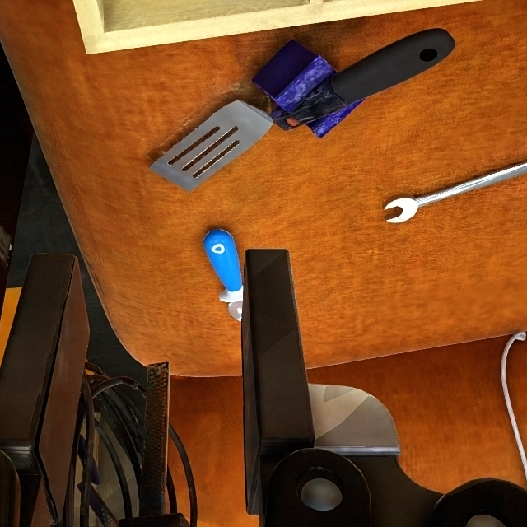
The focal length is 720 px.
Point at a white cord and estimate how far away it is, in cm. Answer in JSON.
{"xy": [518, 334], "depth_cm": 74.1}
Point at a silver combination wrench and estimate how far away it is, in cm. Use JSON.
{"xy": [407, 203], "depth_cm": 56.1}
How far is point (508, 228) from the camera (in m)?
0.605
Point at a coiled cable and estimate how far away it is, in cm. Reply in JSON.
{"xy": [89, 412], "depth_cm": 47.8}
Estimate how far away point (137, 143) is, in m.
0.515
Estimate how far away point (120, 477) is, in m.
0.558
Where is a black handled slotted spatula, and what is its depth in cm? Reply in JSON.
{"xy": [324, 94], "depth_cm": 42.2}
